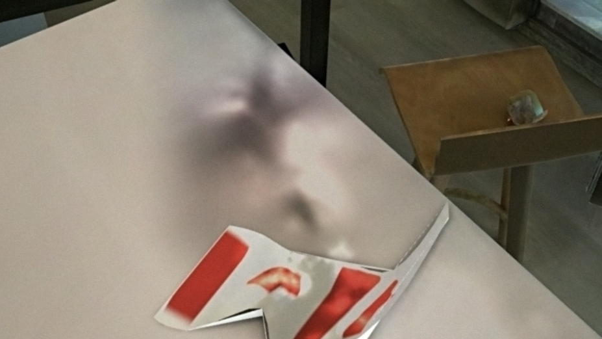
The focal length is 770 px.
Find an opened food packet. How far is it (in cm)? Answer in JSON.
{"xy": [523, 105], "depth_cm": 142.9}
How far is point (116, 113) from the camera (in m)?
1.059
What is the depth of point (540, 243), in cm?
204.9
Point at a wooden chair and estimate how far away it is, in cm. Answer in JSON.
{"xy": [464, 121], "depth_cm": 149.5}
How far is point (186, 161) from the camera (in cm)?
100.0
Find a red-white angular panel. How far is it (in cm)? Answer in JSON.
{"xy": [297, 287], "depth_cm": 86.2}
